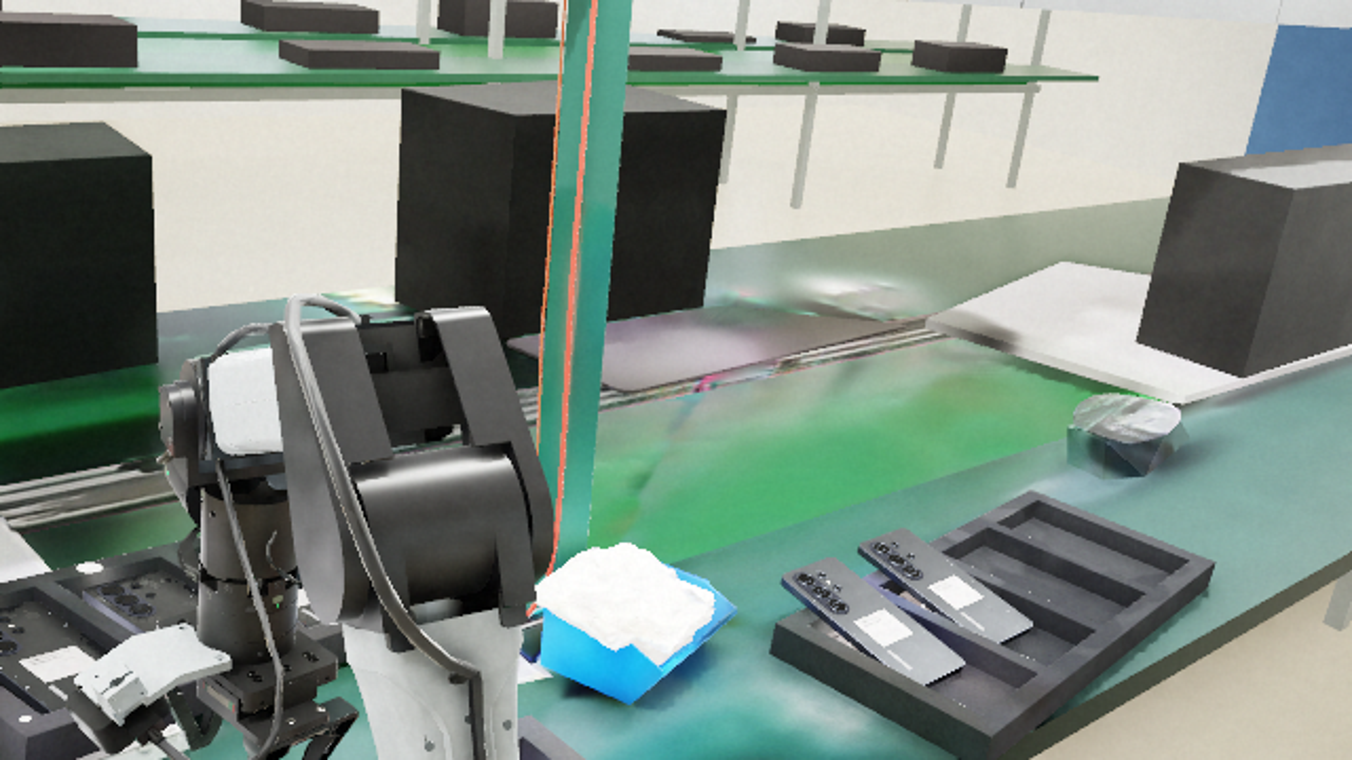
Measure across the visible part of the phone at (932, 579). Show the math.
Actual size ≈ 16.9 cm
Opposite edges: (876, 538), (1013, 639)
Size in the image = √((1013 - 876)² + (639 - 538)²) = 170 px
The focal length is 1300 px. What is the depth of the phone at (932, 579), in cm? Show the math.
Distance = focal length × actual size / size in the image = 1300 × 16.9 / 170 = 129.2 cm
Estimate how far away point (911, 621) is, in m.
1.202
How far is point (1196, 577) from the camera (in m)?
1.351
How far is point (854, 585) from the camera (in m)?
1.230
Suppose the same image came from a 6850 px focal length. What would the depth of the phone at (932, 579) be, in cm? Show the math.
Distance = focal length × actual size / size in the image = 6850 × 16.9 / 170 = 681.0 cm
